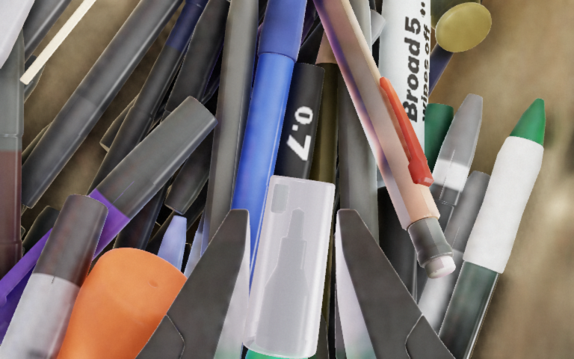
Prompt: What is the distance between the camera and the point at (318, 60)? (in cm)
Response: 18

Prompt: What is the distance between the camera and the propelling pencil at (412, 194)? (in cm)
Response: 15

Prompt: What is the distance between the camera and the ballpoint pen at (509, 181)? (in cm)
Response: 16

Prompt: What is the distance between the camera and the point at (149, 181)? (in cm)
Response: 16

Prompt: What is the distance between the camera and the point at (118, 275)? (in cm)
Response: 14

